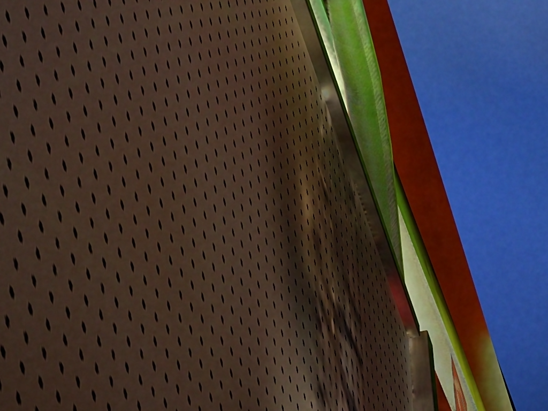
farther item, pixel (276, 218) vs pixel (336, 25) - pixel (336, 25)
pixel (276, 218) → pixel (220, 272) length - 19 cm
pixel (458, 385) distance from viewpoint - 190 cm
pixel (107, 285) z distance from camera - 88 cm
pixel (220, 272) z-depth - 110 cm
